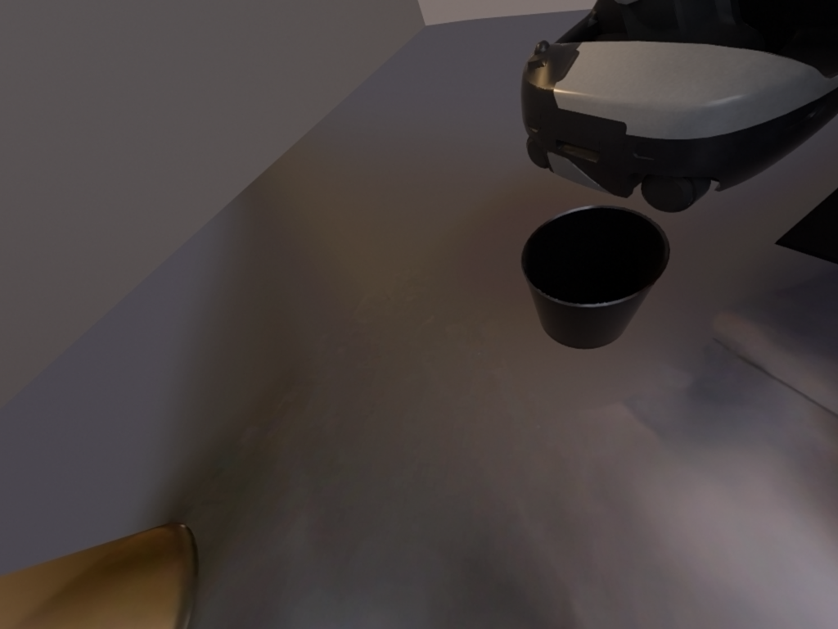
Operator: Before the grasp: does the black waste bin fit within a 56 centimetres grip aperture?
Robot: Yes.
